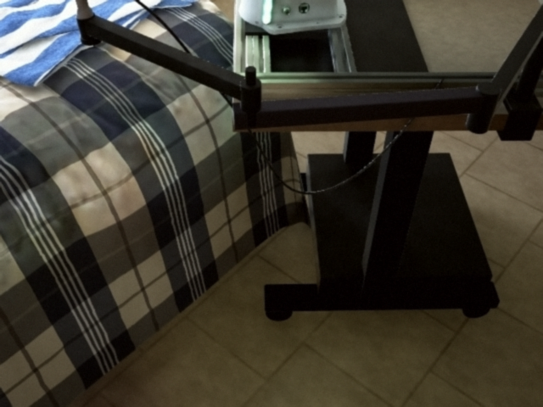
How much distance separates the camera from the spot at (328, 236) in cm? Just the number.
168
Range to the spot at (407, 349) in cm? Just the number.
166
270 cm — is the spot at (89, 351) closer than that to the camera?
yes
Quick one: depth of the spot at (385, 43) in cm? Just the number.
131
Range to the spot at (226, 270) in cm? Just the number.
163
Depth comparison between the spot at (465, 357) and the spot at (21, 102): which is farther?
spot at (465, 357)
